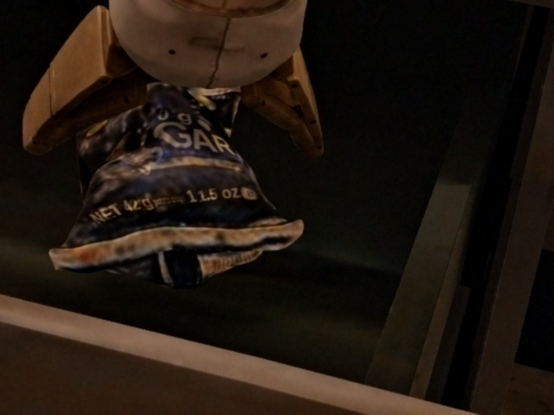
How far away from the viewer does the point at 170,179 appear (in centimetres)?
61.9

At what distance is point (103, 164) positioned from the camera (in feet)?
2.180

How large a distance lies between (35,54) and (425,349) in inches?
20.81

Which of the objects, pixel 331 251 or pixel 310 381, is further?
pixel 331 251

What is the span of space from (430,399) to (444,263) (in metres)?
0.317

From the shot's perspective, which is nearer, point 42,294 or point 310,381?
point 310,381

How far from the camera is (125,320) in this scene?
0.630 m

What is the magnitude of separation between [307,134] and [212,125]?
0.063 meters

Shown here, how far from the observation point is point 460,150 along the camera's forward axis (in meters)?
0.638

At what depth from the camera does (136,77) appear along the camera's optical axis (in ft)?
1.869

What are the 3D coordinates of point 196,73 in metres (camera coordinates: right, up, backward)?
(-0.038, 0.063, -0.529)

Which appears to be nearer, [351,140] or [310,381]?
[310,381]

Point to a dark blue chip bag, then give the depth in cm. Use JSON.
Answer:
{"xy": [152, 206], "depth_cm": 60.9}

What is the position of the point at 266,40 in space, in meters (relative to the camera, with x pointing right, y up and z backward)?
(-0.005, 0.077, -0.516)

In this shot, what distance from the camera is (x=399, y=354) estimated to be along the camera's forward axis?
0.475 metres

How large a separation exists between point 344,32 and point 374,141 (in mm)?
145

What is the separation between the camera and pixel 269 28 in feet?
1.668

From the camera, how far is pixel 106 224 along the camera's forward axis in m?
0.597
